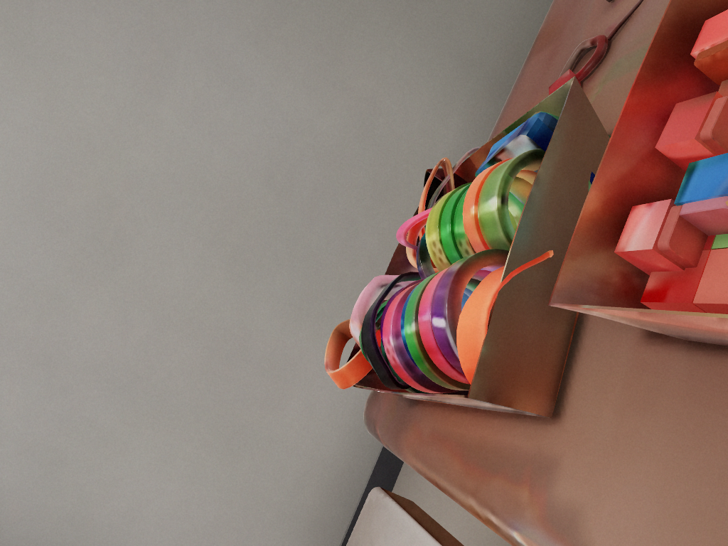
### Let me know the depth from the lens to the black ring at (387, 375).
216 mm

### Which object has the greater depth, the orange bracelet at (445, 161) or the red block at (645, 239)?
The orange bracelet

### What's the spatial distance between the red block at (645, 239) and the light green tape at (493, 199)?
65 mm

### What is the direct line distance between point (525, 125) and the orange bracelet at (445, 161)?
73 mm

